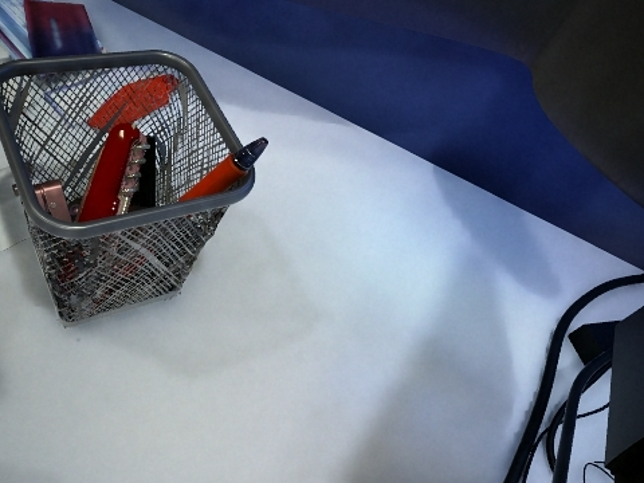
[request] Please tell me the depth of the point at (509, 286) as seen from the camera. Measure in cm. Roughly is fine.
[reply] 44 centimetres.
[request] Tell me if the point at (336, 405) is nearer to the camera than 13 centimetres.
[reply] No.
[request] Nearer to camera: the orange pen located at (227, 173), or the red pocket knife located at (126, 160)?
[reply] The orange pen.
[request] If I'm looking through this camera, how far away is the grey mesh pen holder located at (2, 74), in cm? Roughly is fine.
[reply] 24 centimetres.
